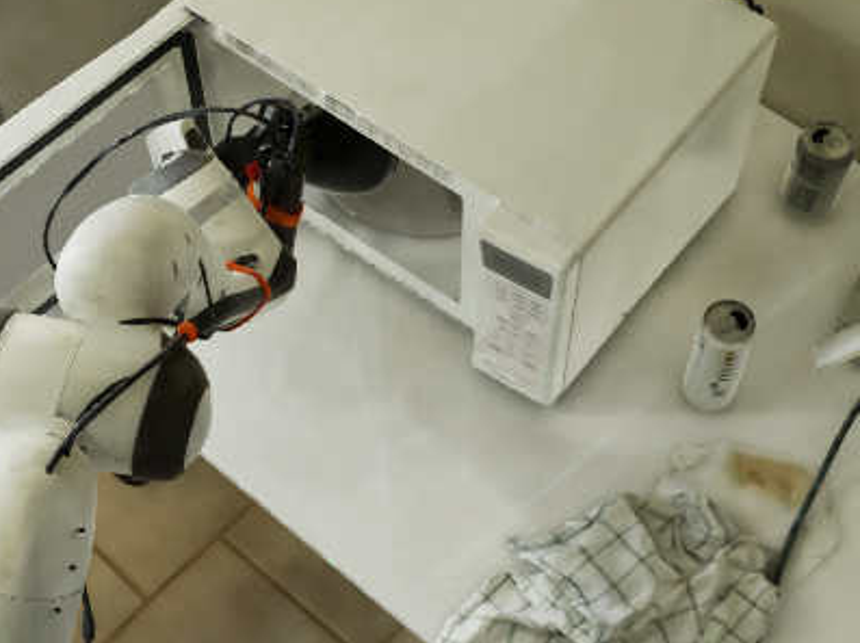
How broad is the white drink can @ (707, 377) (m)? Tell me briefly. In reality, the white drink can @ (707, 377) is 0.06 meters wide.
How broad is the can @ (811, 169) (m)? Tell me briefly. In reality, the can @ (811, 169) is 0.07 meters wide.
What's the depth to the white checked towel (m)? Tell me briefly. Seen from the camera, the white checked towel lies at a depth of 1.75 meters.
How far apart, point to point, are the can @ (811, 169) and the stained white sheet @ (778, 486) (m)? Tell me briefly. The estimated distance from the stained white sheet @ (778, 486) to the can @ (811, 169) is 0.37 meters.
